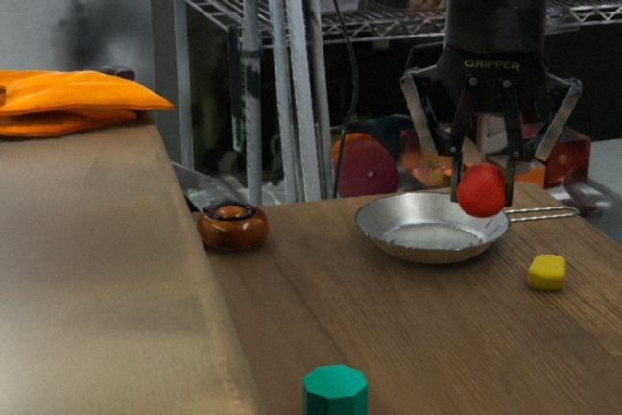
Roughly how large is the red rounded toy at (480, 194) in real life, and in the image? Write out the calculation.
Real span: about 4.3 cm
Opposite edges: (480, 217), (482, 163)
Span in the image = sqrt((482 - 480)^2 + (217 - 163)^2) = 54 px
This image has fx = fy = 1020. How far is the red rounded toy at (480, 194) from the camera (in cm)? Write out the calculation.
Depth = focal length * real span / span in the image = 1020 * 4.3 / 54 = 81.2 cm
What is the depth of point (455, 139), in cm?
78.8
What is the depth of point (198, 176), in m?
2.294
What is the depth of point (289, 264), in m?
0.862
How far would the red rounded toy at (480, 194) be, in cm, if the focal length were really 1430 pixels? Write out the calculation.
Depth = focal length * real span / span in the image = 1430 * 4.3 / 54 = 113.9 cm
